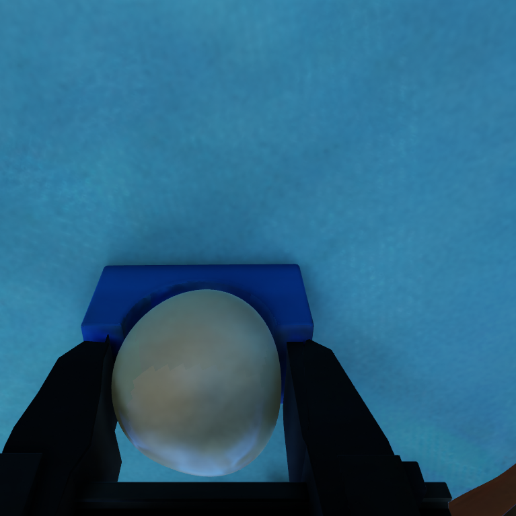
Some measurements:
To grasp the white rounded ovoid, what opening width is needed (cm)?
I'd say 3.9 centimeters.
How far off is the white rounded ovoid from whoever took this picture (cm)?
I'd say 10.2 centimeters.
